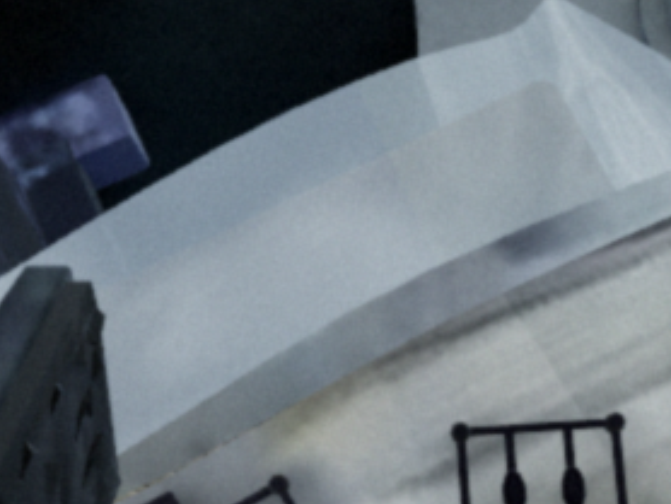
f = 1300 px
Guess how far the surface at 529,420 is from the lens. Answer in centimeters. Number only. 32.3
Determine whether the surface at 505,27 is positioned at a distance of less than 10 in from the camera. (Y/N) N
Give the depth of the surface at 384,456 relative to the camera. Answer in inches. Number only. 12.7
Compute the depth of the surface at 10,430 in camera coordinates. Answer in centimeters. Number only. 9.3
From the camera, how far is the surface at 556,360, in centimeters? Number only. 32.7
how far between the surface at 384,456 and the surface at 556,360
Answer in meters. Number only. 0.050
